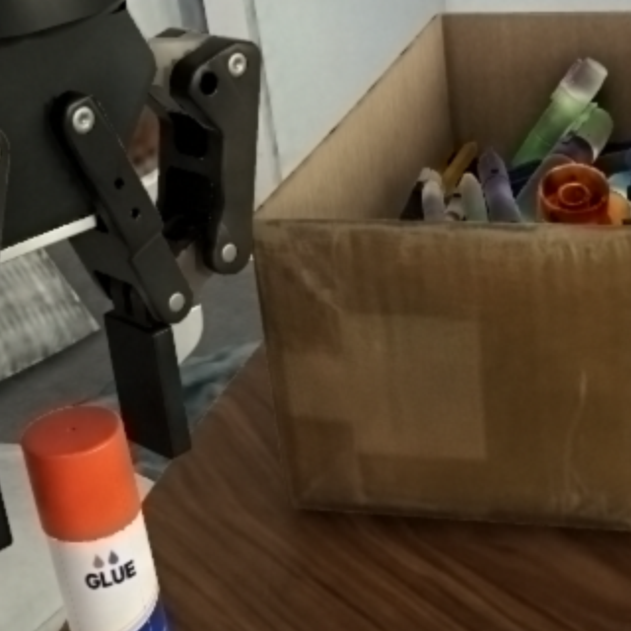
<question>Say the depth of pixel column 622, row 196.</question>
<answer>24.1 inches</answer>
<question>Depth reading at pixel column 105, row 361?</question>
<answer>70.8 inches</answer>
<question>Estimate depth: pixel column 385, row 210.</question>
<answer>24.4 inches</answer>
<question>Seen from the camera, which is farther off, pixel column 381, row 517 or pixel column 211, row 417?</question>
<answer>pixel column 211, row 417</answer>
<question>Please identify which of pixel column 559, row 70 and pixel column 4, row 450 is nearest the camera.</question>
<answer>pixel column 559, row 70</answer>
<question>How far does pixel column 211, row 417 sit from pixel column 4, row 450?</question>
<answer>22.9 inches</answer>
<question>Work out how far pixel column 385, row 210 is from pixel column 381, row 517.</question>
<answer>5.7 inches</answer>
